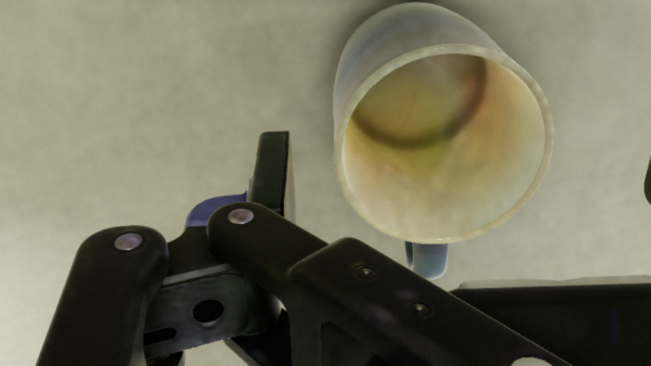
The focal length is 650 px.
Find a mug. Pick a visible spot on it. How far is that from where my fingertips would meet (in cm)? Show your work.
Where the fingertips would meet: at (460, 136), depth ≈ 16.9 cm
Mug: at (414, 70), depth ≈ 23.2 cm
Forward = object depth - fingertip depth = 23.2 - 16.9 = 6.3 cm
Right of the fingertips ≈ -0.3 cm
Down from the fingertips ≈ -2.8 cm
Total distance = √(forward² + right² + down²) = √(6.3² + (-0.3)² + (-2.8)²) = 6.9 cm
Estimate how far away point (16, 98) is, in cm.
24.1
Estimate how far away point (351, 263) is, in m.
0.091
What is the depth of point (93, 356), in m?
0.083
